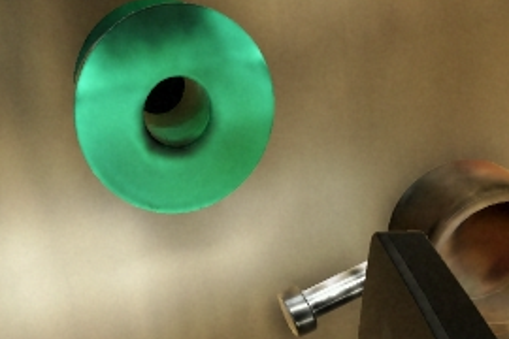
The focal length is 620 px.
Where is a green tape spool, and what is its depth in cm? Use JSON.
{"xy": [202, 51], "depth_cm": 14.3}
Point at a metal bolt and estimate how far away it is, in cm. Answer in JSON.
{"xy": [300, 317], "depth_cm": 19.4}
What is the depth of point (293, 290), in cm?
19.8
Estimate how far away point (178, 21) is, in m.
0.140
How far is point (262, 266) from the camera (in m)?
0.202
